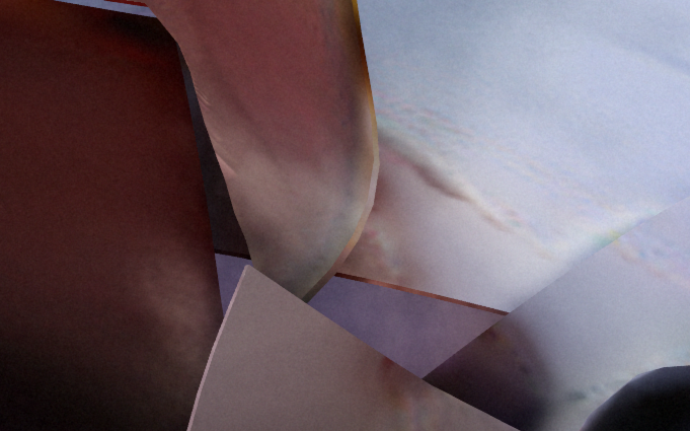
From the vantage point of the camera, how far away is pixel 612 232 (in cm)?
35.7

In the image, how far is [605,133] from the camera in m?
0.368

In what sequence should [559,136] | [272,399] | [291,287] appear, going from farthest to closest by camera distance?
[559,136] > [291,287] > [272,399]

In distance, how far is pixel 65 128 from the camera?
33.3cm

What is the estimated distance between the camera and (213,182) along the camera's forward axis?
0.346 m

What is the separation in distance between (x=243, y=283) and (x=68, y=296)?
0.031 m

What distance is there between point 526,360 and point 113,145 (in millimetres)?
73

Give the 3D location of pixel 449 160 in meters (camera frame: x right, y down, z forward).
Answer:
(0.017, -0.009, 0.356)

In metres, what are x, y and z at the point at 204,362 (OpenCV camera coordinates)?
(-0.020, 0.021, 0.311)

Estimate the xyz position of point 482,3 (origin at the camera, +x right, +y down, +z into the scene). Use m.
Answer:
(0.024, -0.037, 0.380)

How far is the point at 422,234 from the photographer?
0.346m

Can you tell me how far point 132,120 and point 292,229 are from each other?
37 mm

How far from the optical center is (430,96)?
364mm

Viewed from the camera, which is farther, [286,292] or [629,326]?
[629,326]

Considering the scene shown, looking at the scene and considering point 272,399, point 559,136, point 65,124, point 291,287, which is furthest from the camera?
point 559,136

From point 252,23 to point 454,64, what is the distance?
63 millimetres

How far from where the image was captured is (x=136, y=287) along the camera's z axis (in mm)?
316

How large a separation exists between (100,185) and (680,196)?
0.333ft

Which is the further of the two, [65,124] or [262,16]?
[65,124]

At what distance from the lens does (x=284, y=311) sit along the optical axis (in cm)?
29.7

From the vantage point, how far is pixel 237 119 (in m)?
0.328

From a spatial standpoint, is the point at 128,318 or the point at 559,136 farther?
the point at 559,136

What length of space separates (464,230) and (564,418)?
35mm
